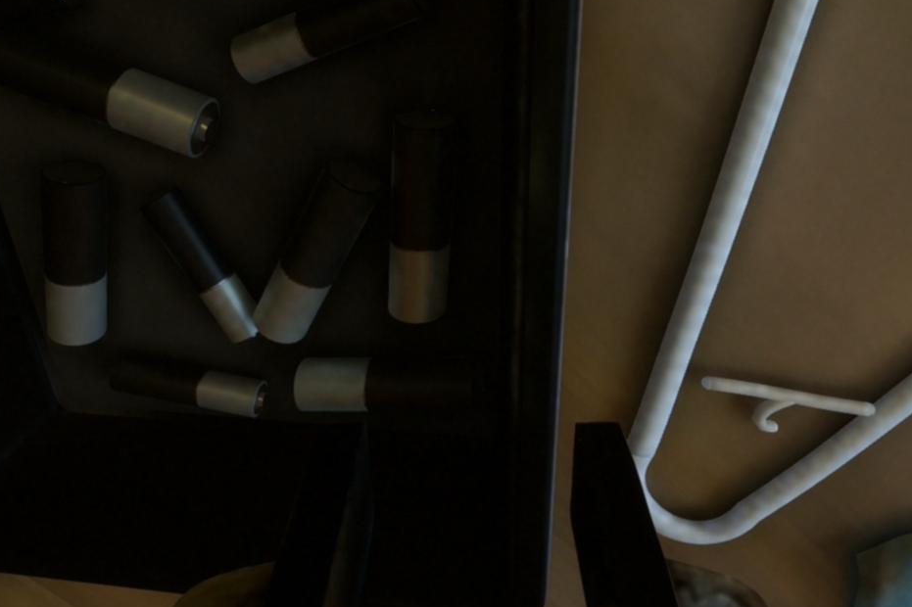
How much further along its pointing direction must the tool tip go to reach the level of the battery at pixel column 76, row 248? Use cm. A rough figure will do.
8
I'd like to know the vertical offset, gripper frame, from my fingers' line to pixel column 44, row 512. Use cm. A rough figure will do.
down: 7
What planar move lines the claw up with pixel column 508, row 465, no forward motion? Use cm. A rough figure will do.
right: 1 / down: 6
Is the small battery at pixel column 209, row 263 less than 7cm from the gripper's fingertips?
no
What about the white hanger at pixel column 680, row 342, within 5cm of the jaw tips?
no
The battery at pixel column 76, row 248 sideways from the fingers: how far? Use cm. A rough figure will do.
left: 10
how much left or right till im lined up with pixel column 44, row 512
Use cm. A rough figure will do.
left: 12
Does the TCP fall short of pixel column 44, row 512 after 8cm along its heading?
no
